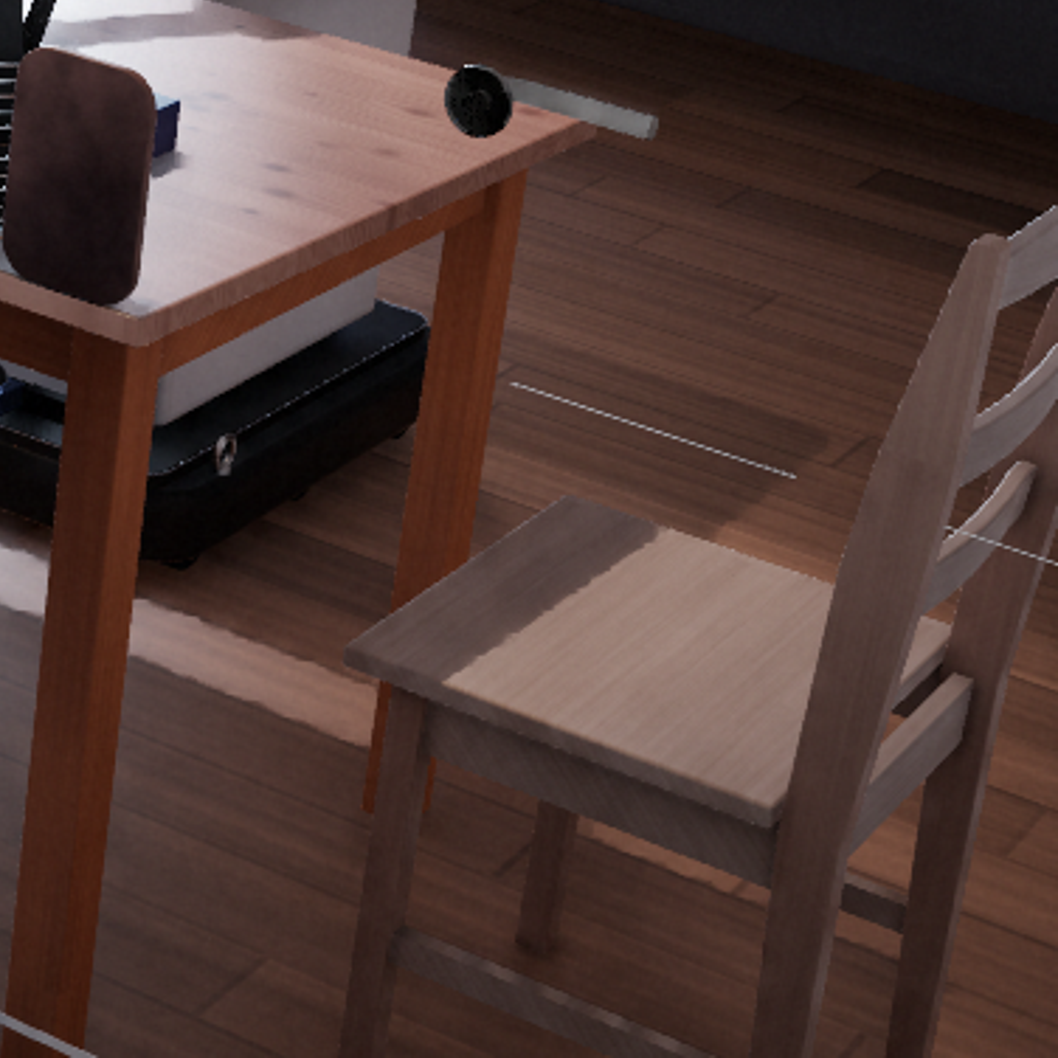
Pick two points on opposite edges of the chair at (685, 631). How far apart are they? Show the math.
Physical size: about 54.7 cm
Opposite edges: (365, 631), (1021, 631)
Size in the image = 1021 - 365 = 656 px
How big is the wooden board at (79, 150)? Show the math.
Physical size: about 18.5 cm
Opposite edges: (65, 292), (90, 56)
Size in the image = sqrt((90 - 65)^2 + (292 - 56)^2) = 237 px
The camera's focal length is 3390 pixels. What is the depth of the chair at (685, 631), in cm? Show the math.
Depth = focal length * physical size / size in the image = 3390 * 54.7 / 656 = 282.7 cm
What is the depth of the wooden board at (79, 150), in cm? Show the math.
Depth = focal length * physical size / size in the image = 3390 * 18.5 / 237 = 264.6 cm
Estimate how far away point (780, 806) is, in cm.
256.1
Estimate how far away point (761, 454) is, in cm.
428.8
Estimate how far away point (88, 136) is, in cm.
248.8
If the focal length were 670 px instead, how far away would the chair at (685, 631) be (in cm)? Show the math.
Depth = focal length * physical size / size in the image = 670 * 54.7 / 656 = 55.9 cm
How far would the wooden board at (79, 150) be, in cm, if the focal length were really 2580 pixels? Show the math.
Depth = focal length * physical size / size in the image = 2580 * 18.5 / 237 = 201.4 cm
